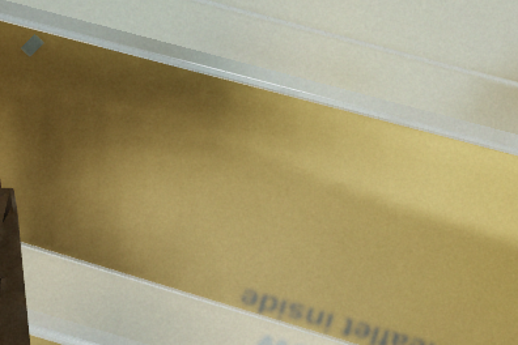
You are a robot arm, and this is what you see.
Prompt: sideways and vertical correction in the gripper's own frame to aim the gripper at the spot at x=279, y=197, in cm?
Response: 0.9 centimetres to the left, 3.9 centimetres down

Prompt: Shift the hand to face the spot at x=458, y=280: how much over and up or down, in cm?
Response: 4.5 centimetres to the right, 6.4 centimetres down

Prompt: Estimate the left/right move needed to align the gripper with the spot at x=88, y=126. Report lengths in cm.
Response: 6.4 centimetres to the left

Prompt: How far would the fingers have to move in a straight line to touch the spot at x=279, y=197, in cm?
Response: 12.2 centimetres

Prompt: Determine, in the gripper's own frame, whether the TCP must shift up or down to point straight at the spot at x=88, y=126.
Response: down

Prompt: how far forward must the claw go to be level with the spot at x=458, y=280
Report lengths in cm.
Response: 11.3 centimetres

